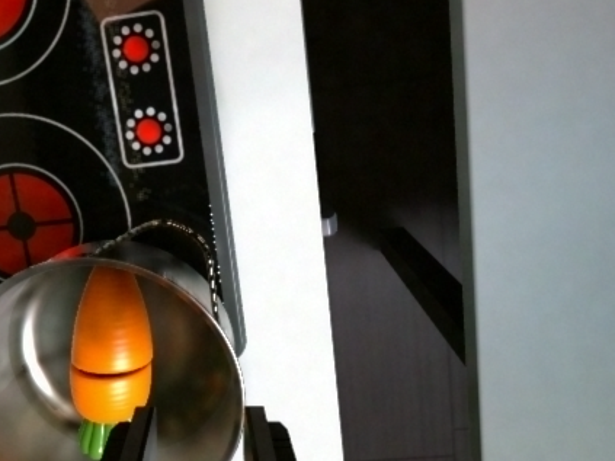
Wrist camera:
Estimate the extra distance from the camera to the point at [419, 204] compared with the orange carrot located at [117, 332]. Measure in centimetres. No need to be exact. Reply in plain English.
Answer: 62 centimeters, approximately.
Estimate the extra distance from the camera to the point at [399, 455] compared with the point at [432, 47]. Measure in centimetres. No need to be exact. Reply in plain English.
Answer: 17 centimeters, approximately.
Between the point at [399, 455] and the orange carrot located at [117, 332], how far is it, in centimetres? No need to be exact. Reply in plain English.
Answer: About 83 centimeters apart.
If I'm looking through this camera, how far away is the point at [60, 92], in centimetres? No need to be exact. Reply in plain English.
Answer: It's about 23 centimeters away.
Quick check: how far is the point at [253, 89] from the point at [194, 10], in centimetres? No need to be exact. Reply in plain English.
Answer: Just about 4 centimeters.
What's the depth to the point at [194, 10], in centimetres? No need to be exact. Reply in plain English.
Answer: The camera is 23 centimeters from the point at [194, 10].
